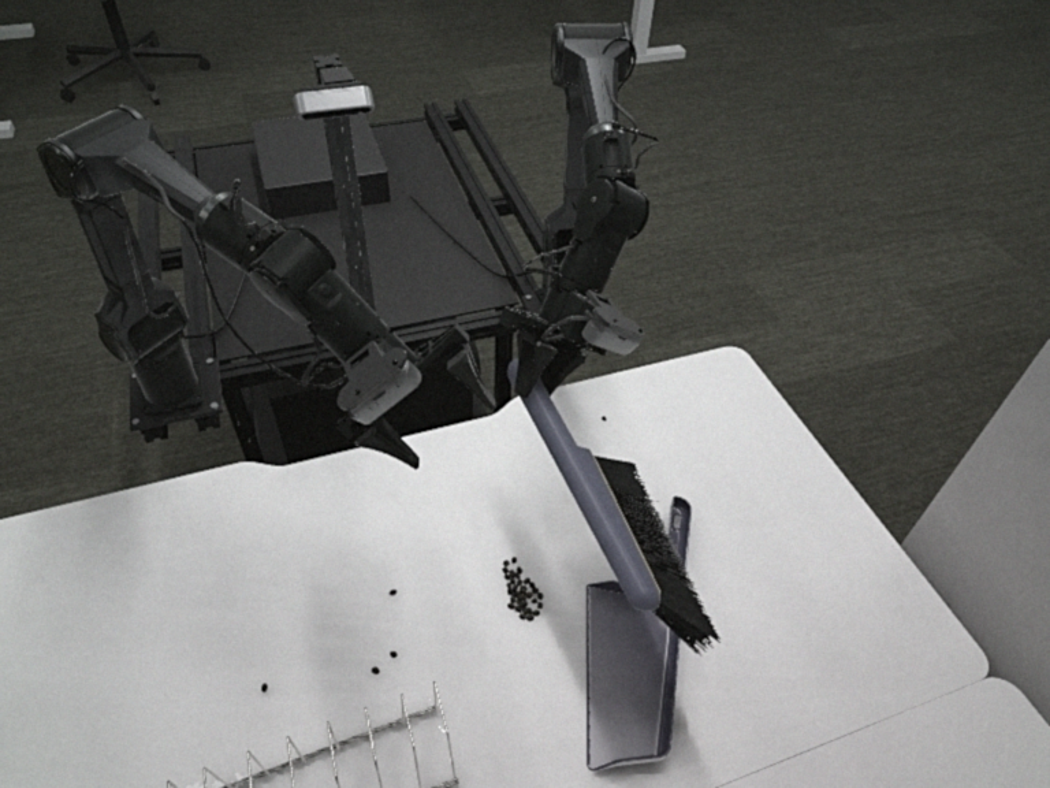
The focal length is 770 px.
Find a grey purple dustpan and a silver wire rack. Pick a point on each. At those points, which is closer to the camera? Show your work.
Grey purple dustpan: pixel (626, 653), depth ≈ 91.3 cm
Silver wire rack: pixel (304, 757), depth ≈ 81.2 cm
Compare the depths: 81.2 < 91.3
Closer to the camera: silver wire rack
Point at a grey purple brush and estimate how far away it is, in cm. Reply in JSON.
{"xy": [637, 550], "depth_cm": 78.9}
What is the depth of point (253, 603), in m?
0.94
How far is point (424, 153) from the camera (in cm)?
165.7
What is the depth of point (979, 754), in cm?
85.0
